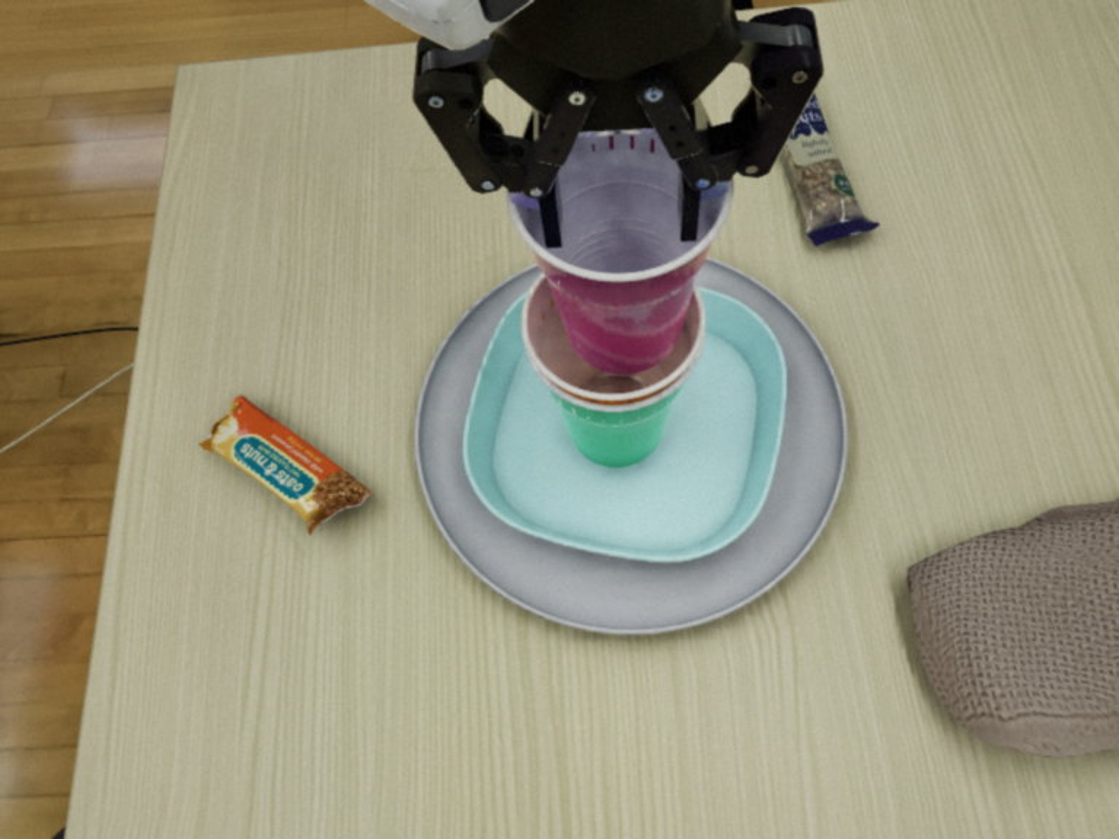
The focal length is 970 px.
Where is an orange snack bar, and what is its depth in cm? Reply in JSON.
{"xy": [300, 490], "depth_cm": 57.8}
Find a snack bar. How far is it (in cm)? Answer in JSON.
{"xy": [813, 156], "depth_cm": 67.5}
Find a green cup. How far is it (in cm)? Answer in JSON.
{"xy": [606, 426], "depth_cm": 51.1}
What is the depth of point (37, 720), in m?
1.257
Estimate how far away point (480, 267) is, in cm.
67.2
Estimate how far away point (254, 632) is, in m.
0.568
